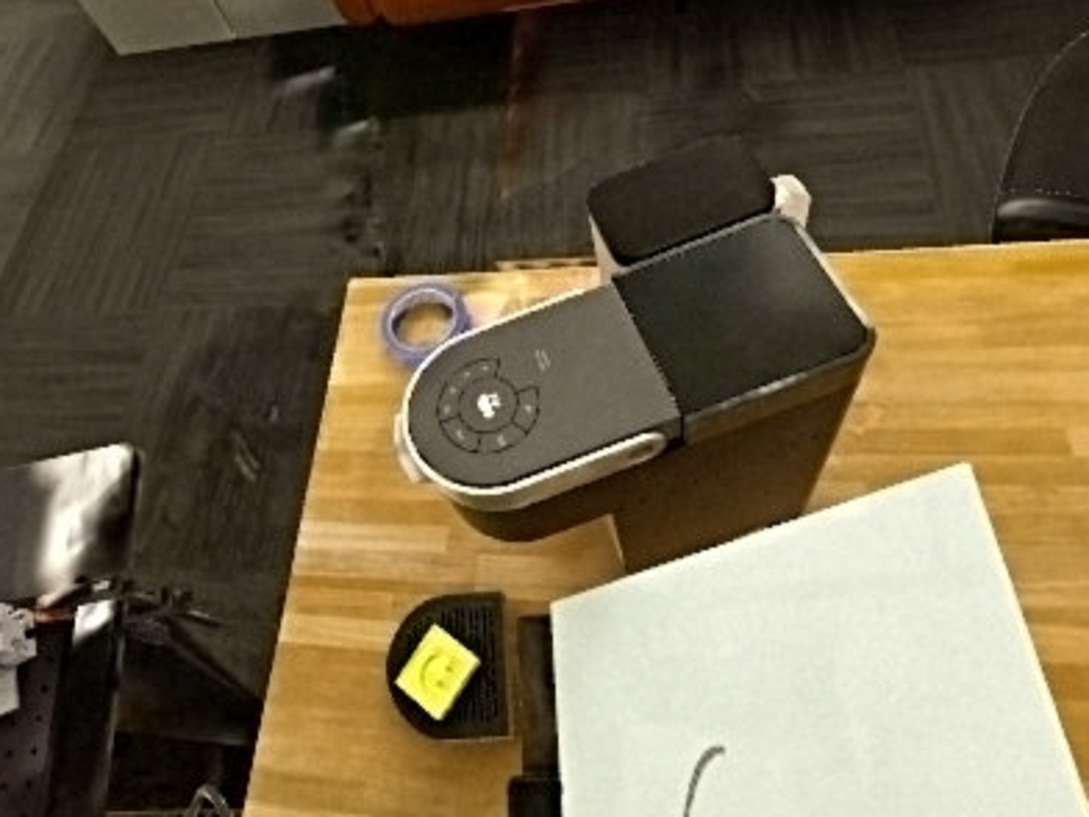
object length the container located at [715, 179]:
4.8 inches
true width of the coffee machine drip tray:
4.5 inches
farther one between the whiteboard and the coffee machine located at [737, 359]:
the coffee machine
farther one between the coffee machine drip tray and the container located at [715, 179]:
the coffee machine drip tray
